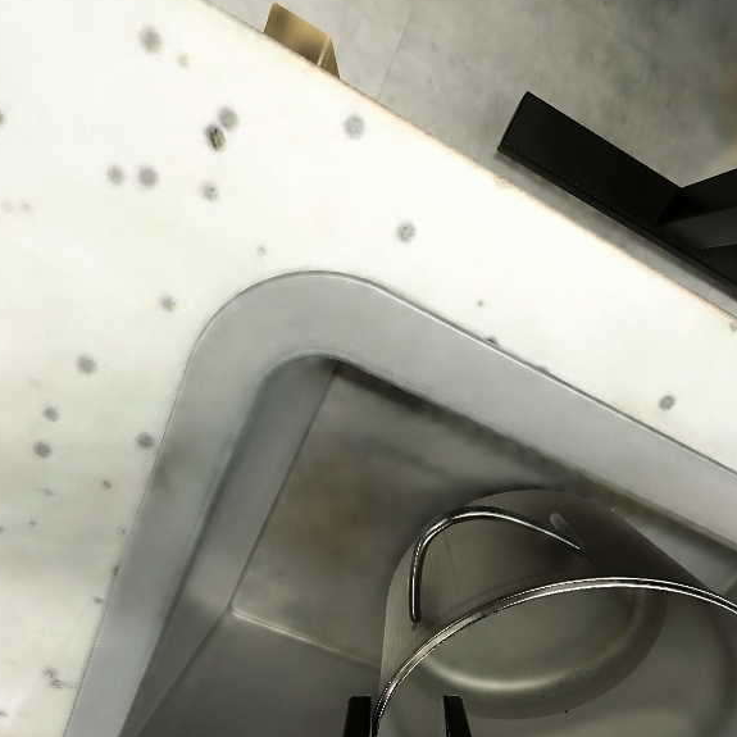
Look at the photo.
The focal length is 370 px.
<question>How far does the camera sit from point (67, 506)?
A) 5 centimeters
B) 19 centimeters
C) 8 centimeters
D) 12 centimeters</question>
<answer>C</answer>
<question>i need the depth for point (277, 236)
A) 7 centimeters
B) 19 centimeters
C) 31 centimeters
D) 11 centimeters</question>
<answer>A</answer>
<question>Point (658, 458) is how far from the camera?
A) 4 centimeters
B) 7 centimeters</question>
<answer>B</answer>
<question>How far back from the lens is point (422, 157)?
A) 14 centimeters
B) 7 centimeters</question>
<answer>B</answer>
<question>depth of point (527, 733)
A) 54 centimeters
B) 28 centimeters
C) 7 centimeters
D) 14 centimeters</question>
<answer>D</answer>
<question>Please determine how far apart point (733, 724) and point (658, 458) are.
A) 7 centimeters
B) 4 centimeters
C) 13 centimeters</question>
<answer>C</answer>
